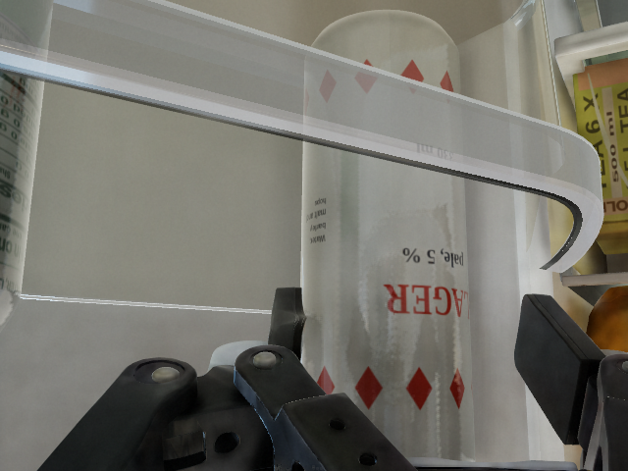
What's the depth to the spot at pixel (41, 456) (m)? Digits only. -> 0.195
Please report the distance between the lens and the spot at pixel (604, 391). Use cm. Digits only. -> 11.5
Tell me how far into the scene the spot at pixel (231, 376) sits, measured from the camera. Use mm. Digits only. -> 125
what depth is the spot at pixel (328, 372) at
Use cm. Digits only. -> 18.4
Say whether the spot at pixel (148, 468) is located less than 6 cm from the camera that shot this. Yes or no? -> no
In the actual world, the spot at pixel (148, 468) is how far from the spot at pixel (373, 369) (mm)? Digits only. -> 90
